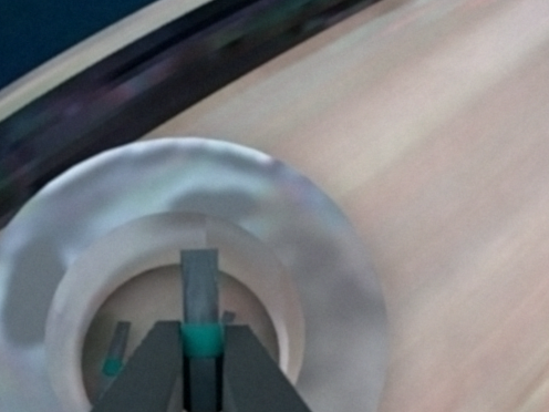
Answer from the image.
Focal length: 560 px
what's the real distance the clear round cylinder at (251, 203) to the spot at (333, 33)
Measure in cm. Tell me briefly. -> About 10.1 centimeters apart.
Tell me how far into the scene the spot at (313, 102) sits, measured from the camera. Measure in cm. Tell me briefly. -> Around 18.9 centimeters.
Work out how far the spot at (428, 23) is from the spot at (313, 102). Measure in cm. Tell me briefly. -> Just about 6.6 centimeters.
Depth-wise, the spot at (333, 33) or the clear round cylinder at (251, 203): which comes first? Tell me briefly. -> Looks like the clear round cylinder at (251, 203).
